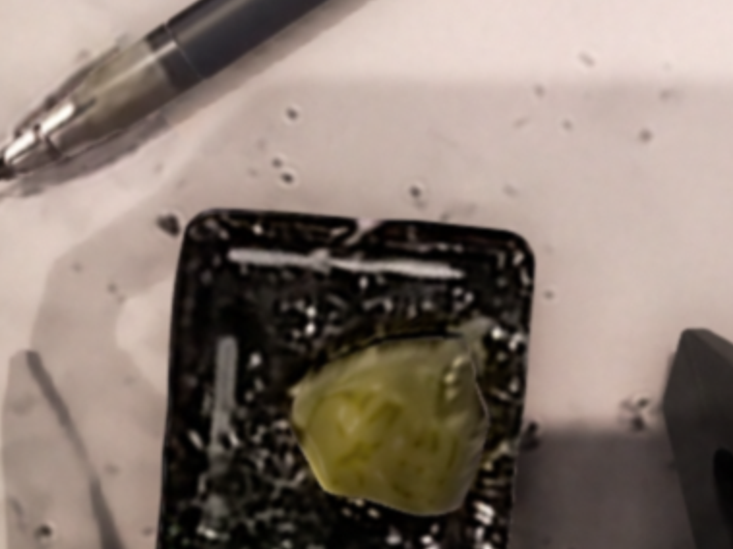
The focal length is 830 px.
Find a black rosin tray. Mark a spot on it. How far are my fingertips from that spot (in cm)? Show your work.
Where the fingertips would meet: at (321, 365), depth ≈ 10.7 cm
Black rosin tray: at (312, 385), depth ≈ 11.1 cm
Ahead = object depth - fingertip depth = 11.1 - 10.7 = 0.4 cm
Right of the fingertips ≈ -0.1 cm
Down from the fingertips ≈ 0.3 cm
Distance = √(ahead² + right² + down²) = √(0.4² + (-0.1)² + 0.3²) = 0.5 cm
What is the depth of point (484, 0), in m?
0.12
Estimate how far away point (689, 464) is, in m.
0.10
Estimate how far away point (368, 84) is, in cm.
11.7
